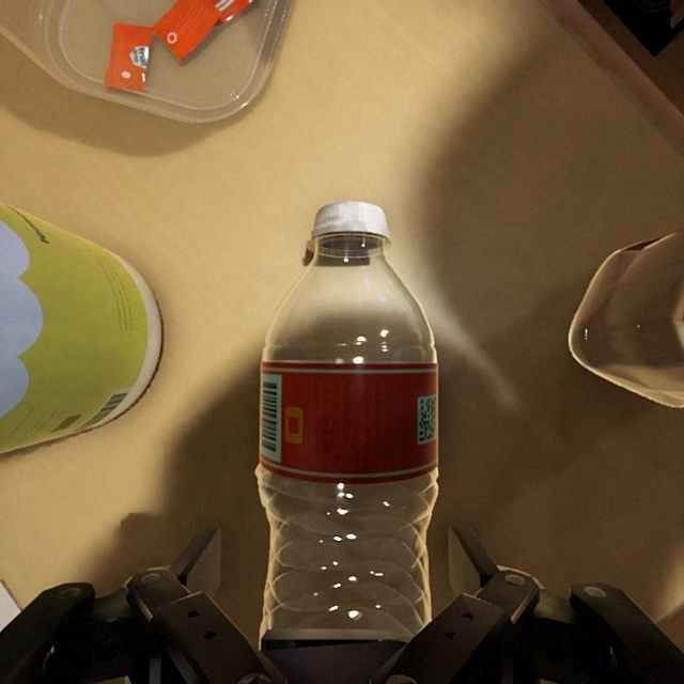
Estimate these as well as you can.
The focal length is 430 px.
depth from camera for the clear empty plastic bottle at (363, 385)
Answer in centimetres. 12.8
what is distance of the point at (44, 368) to the camera
Answer in centimetres. 11.9
Camera distance of the point at (53, 515)? Answer in centimetres. 19.5
Of the two, the point at (555, 366) and the point at (28, 310), which is closest to the camera? point at (28, 310)
Camera-to-point at (9, 524) range? Answer in centimetres. 19.5
distance from camera to the point at (187, 369)? Answer in centimetres. 19.6
Let me know the depth of the point at (587, 151). Answer in centimetres. 19.4
